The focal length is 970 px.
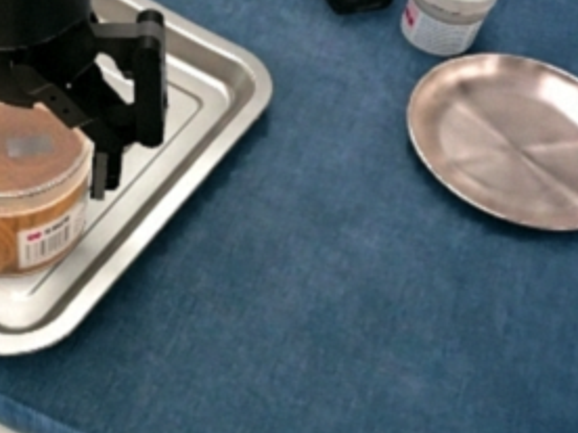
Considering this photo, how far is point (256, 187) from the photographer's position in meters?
0.546

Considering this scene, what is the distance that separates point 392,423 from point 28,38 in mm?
249

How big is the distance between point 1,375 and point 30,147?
108 mm

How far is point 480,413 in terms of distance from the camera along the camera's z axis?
1.594 feet

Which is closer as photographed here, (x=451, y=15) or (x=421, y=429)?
(x=421, y=429)

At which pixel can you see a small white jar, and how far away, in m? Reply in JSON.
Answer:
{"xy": [455, 36], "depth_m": 0.631}

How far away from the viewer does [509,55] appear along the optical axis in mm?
635

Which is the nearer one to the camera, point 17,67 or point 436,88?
point 17,67

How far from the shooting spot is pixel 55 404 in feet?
1.442

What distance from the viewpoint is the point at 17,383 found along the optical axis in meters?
0.442

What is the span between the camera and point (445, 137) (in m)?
0.597

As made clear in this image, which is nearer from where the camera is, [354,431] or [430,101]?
[354,431]

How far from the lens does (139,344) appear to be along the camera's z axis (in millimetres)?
469

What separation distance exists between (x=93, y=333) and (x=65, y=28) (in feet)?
0.540

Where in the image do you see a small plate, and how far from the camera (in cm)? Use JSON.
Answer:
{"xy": [476, 128], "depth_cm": 60.7}

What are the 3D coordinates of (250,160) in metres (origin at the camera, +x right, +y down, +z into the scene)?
(-0.022, -0.032, 0.557)

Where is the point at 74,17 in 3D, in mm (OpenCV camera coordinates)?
(-82, -77, 367)

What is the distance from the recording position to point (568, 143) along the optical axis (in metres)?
0.614

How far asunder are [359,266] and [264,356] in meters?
0.079
